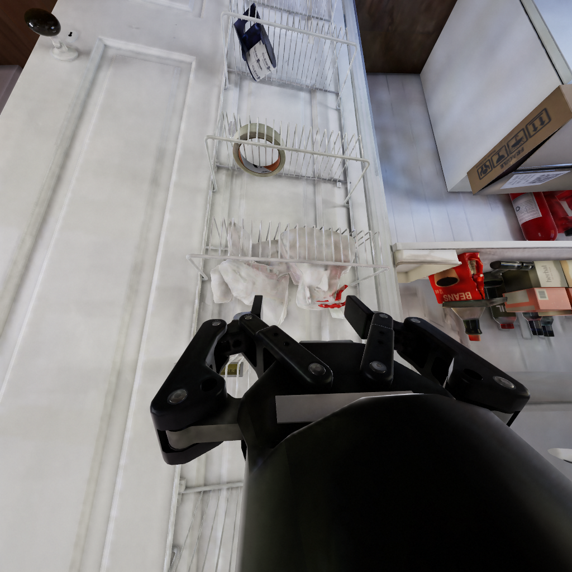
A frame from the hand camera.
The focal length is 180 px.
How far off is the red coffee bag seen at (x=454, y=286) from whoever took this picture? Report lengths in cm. 52.8
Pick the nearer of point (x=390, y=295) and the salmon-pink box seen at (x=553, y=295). point (x=390, y=295)
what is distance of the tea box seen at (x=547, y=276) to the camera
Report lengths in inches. 21.9
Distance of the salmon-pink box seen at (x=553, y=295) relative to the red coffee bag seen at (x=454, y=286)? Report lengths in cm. 31.7
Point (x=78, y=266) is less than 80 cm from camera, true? Yes.
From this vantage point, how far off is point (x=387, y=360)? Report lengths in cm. 7.8
